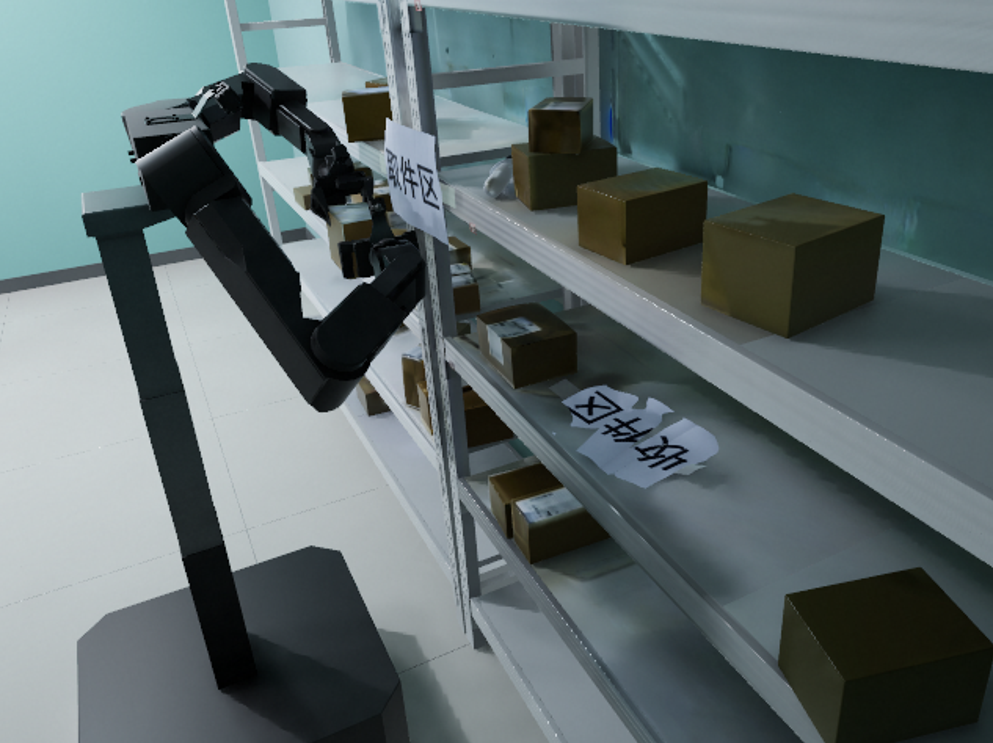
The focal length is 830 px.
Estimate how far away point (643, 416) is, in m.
1.449
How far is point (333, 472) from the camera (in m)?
2.898
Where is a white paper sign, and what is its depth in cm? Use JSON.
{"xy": [702, 444], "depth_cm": 136.1}
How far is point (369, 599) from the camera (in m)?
2.319
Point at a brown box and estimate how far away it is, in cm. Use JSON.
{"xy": [877, 690], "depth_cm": 80.5}
